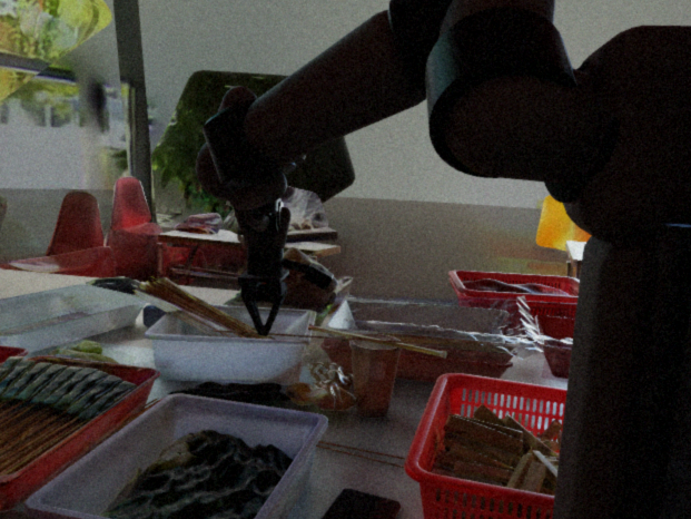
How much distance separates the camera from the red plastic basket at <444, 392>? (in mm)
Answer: 957
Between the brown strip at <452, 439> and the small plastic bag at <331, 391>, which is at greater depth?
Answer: small plastic bag
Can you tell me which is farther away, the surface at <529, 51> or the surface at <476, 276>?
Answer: surface at <476, 276>
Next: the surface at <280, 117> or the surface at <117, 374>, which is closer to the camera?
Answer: surface at <280, 117>
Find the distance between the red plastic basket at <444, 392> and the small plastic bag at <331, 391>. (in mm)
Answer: 195
